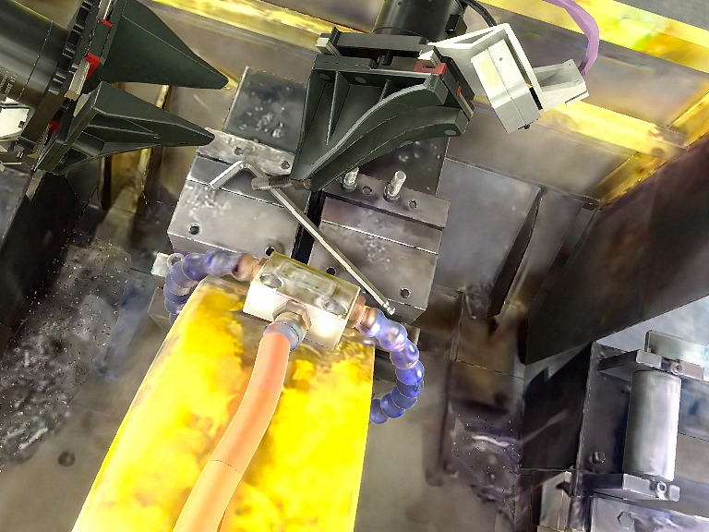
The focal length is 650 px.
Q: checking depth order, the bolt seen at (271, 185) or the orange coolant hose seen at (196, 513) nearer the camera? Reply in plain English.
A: Should be the orange coolant hose.
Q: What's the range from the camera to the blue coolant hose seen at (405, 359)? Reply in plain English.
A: Estimated at 34.9 centimeters.
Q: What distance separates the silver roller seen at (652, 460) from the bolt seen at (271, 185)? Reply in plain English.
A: Estimated: 50.8 centimeters.
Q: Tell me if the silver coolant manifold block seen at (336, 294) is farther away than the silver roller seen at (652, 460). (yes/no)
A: no
